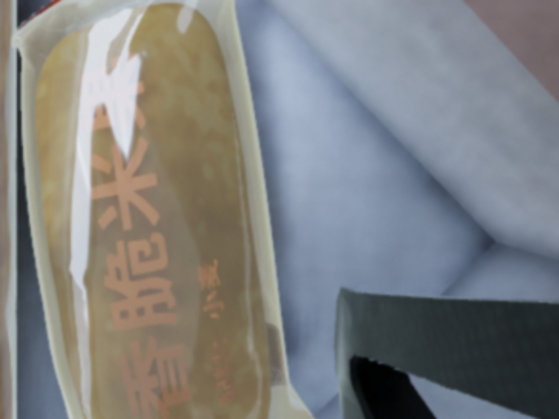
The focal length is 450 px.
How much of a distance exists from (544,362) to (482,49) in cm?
4.6

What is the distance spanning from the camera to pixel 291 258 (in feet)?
0.38

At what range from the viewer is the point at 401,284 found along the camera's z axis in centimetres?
12.5

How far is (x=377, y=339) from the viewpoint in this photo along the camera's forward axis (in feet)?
0.21

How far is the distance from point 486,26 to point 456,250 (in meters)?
0.07

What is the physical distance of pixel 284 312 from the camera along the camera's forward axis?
0.386 feet

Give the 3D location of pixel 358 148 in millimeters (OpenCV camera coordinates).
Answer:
(16, -15, 117)

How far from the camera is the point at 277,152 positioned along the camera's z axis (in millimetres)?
111

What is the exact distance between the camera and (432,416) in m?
0.07

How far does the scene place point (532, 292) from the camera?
11.1cm

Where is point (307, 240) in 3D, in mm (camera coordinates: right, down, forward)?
(5, 7, 117)

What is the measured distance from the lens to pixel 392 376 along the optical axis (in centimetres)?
7.3

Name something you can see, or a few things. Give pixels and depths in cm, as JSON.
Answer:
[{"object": "oblong wrapped snack", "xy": [160, 75], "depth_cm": 7.5}]
